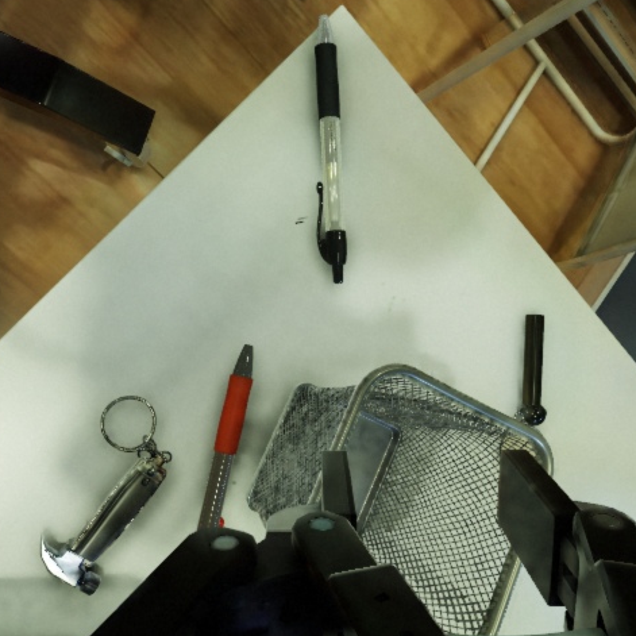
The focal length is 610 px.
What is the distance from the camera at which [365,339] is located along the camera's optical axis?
341 mm

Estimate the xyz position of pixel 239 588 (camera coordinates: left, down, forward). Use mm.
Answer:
(14, 48, 107)

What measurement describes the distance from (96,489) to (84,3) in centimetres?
94.3

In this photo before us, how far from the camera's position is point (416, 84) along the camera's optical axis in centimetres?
120.4

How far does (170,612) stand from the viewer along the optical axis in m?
0.092

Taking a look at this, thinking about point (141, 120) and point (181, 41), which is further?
point (181, 41)

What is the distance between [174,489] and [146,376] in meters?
0.058

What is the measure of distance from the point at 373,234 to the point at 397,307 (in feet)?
0.144

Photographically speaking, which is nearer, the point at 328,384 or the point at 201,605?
the point at 201,605

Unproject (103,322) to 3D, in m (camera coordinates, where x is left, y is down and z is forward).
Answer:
(0.102, 0.002, 0.290)

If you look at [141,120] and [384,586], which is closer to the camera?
[384,586]

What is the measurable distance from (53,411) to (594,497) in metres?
0.340

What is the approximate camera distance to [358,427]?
33.6 cm

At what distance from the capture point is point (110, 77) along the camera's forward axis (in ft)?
3.255

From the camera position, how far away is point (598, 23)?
1358mm

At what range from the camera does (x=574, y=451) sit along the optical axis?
39.7 cm

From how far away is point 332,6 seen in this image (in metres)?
1.139
